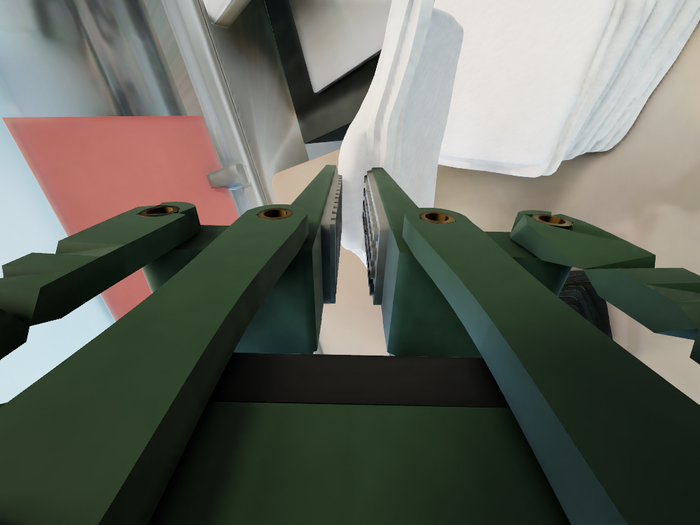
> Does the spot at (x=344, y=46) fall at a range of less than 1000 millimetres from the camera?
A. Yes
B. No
A. Yes
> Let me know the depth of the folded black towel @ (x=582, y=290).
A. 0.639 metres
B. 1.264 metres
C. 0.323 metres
C. 0.323 metres
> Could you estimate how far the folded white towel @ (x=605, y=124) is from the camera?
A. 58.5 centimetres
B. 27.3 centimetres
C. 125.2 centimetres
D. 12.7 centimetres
B. 27.3 centimetres
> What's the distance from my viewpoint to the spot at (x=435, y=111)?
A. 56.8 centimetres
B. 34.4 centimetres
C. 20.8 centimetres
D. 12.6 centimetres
C. 20.8 centimetres
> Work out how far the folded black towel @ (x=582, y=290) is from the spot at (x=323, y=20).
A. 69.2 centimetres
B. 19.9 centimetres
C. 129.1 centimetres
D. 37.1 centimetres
A. 69.2 centimetres
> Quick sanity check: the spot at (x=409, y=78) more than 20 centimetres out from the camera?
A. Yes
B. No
B. No
